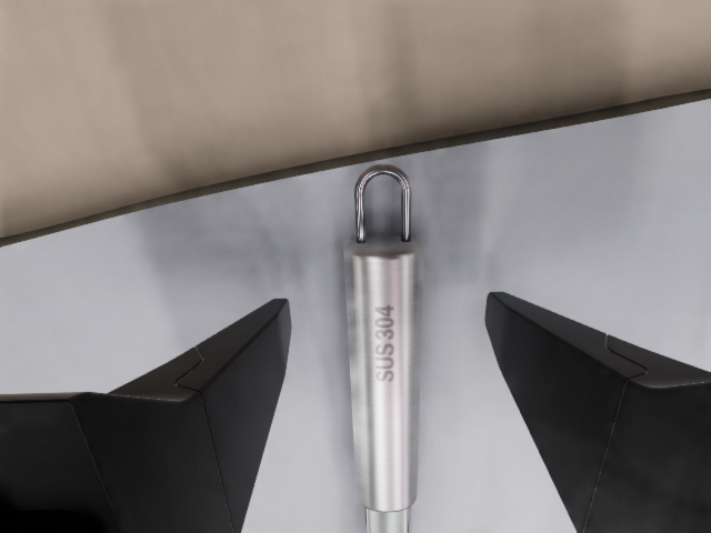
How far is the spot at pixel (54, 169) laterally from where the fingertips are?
left 10.9 cm
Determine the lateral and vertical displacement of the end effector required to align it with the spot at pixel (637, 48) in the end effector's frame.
right 7.0 cm and up 7.0 cm
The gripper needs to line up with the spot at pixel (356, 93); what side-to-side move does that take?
left 0.9 cm
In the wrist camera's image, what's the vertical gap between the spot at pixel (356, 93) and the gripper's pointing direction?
up 5.8 cm
